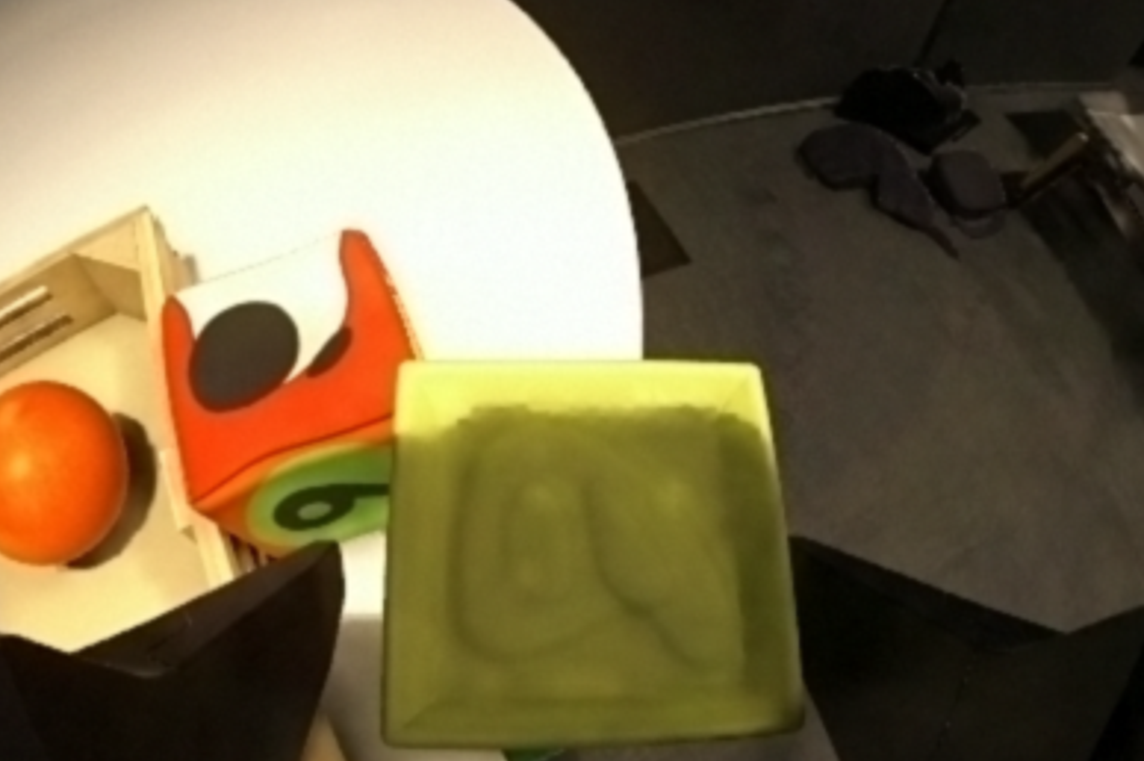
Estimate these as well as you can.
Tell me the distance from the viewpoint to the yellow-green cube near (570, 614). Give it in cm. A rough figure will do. Somewhere near 9 cm.
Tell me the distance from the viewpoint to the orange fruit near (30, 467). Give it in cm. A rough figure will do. Somewhere near 19 cm.
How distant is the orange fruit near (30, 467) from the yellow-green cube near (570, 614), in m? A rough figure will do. Just about 0.20 m.
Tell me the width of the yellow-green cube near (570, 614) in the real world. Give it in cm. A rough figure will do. 5 cm
